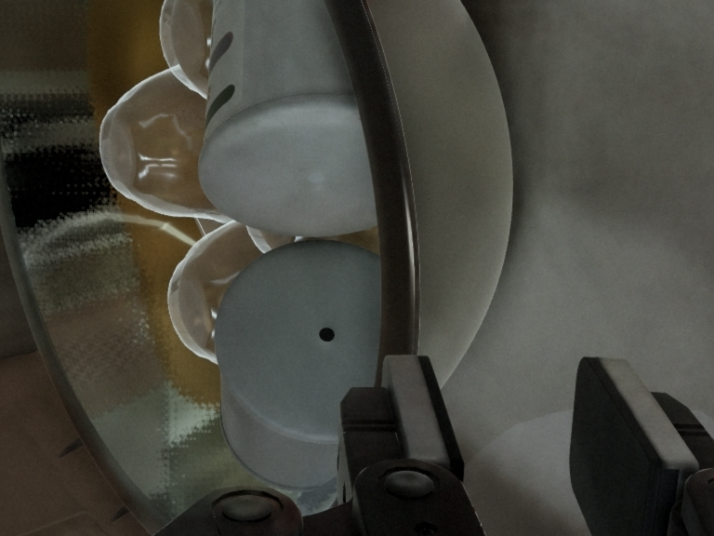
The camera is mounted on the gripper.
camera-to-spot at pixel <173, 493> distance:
11.8 in
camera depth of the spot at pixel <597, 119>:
9.7 in
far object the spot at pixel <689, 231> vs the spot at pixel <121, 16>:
The spot at pixel <121, 16>
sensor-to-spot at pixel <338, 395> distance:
8.7 in
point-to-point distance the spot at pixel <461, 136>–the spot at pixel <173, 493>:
5.4 in
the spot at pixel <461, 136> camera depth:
8.7 in
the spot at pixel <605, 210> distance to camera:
9.8 in
